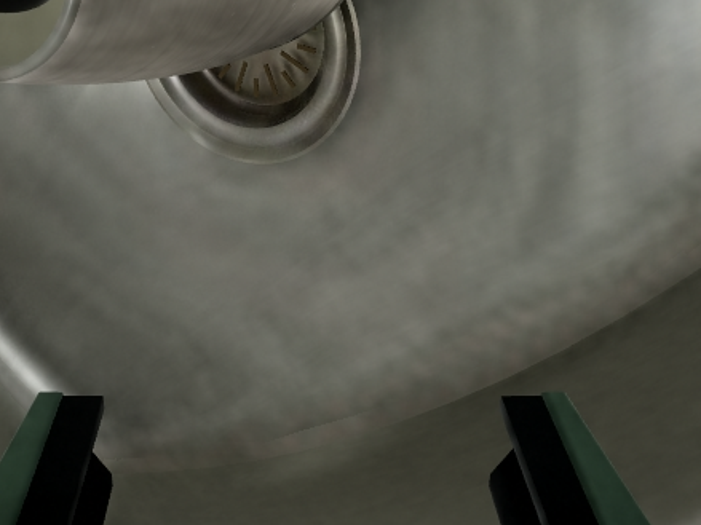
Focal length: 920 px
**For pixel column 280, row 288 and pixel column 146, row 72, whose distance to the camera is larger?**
Pixel column 280, row 288.

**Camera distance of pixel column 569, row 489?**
About 0.148 m from the camera.

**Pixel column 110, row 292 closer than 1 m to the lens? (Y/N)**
Y

